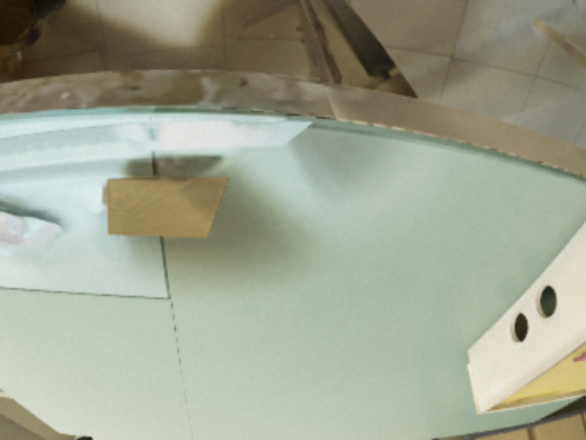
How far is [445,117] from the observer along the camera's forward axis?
0.213 metres

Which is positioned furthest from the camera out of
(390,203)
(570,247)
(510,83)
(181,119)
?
(510,83)

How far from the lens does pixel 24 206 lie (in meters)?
0.188

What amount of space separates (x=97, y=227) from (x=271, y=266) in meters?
0.108

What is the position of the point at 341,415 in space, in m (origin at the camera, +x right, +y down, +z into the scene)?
(0.076, 0.276, 0.519)

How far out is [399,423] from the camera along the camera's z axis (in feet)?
1.948

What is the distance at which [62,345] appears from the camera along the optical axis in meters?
0.313

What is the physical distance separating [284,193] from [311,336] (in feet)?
0.533

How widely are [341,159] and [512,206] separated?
0.116 meters

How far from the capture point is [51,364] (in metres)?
0.346

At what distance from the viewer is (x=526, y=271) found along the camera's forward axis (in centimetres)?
27.3

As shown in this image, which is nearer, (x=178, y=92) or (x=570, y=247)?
(x=178, y=92)

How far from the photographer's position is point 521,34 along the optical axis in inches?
36.00

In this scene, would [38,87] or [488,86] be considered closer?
[38,87]

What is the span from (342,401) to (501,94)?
1029mm

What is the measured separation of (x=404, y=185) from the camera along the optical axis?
203 mm

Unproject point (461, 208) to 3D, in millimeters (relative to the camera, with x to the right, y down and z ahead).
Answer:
(98, -9, 218)
